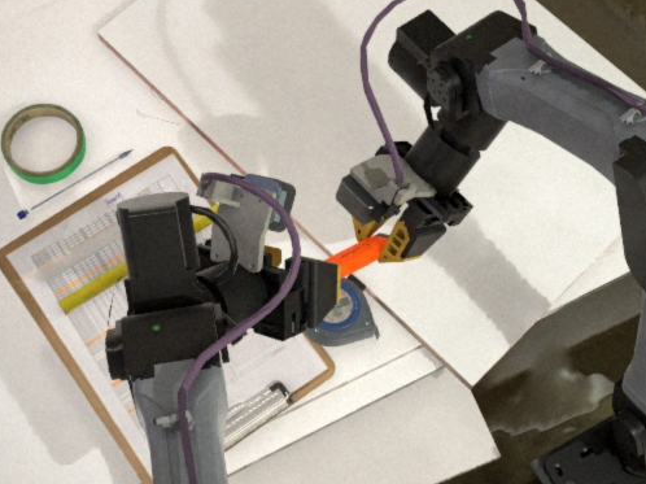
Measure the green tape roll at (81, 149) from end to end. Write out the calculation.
True size ≈ 9.2 cm
Edge pixels: (1, 144), (85, 144)
Apparent size = 85 - 1 = 84 px
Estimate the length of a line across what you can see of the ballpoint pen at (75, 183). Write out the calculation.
True size ≈ 14.4 cm
Edge pixels: (18, 217), (133, 149)
Apparent size = sqrt((133 - 18)^2 + (217 - 149)^2) = 134 px
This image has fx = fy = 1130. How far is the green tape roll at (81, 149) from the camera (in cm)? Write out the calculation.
Distance from the camera = focal length * true size / apparent size = 1130 * 9.2 / 84 = 123.8 cm
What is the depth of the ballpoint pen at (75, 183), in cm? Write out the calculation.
Distance from the camera = focal length * true size / apparent size = 1130 * 14.4 / 134 = 121.4 cm
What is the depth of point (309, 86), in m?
1.267
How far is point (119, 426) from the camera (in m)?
1.150
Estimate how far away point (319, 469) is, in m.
1.198
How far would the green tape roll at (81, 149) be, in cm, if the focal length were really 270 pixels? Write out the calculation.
Distance from the camera = focal length * true size / apparent size = 270 * 9.2 / 84 = 29.6 cm
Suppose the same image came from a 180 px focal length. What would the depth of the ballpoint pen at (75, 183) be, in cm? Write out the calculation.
Distance from the camera = focal length * true size / apparent size = 180 * 14.4 / 134 = 19.3 cm
